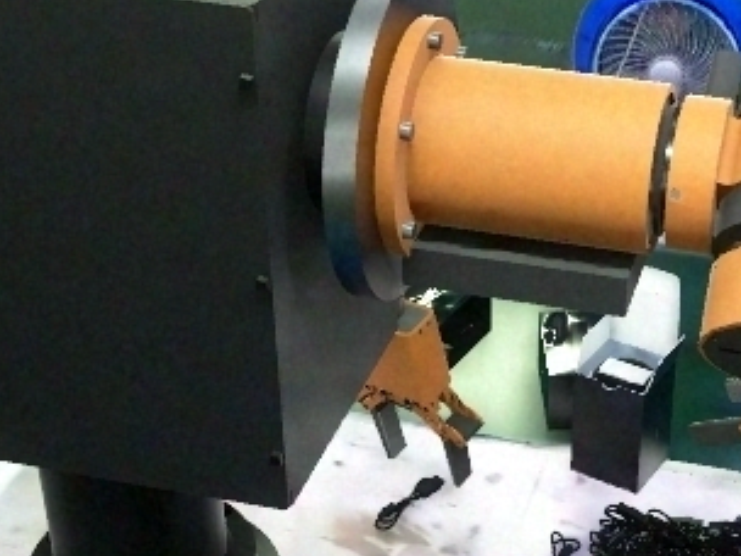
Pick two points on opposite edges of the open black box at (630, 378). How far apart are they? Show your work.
True size ~ 9.4 cm
Endpoints: (575, 371), (674, 385)
Size in pixels = sqrt((674 - 575)**2 + (385 - 371)**2) = 100 px
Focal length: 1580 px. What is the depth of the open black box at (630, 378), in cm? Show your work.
Depth = focal length * true size / size in pixels = 1580 * 9.4 / 100 = 148.5 cm
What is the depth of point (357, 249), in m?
0.718
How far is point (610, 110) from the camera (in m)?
0.723
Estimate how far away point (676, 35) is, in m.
1.957
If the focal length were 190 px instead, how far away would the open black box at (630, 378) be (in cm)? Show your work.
Depth = focal length * true size / size in pixels = 190 * 9.4 / 100 = 17.9 cm
